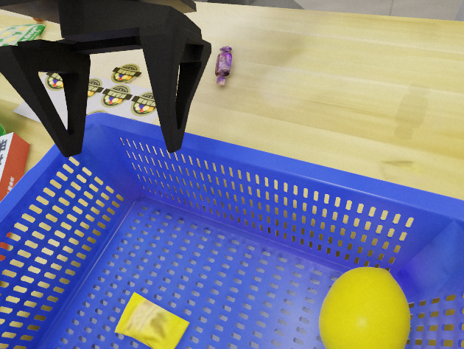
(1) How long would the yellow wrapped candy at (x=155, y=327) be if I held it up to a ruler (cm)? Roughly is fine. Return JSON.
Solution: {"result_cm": 6}
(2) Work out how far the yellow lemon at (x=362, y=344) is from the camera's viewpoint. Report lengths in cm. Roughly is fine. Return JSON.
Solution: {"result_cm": 19}
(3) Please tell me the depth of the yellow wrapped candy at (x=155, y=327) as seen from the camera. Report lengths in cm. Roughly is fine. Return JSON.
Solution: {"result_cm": 27}
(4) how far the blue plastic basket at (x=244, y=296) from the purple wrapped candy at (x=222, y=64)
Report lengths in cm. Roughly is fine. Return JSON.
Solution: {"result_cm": 30}
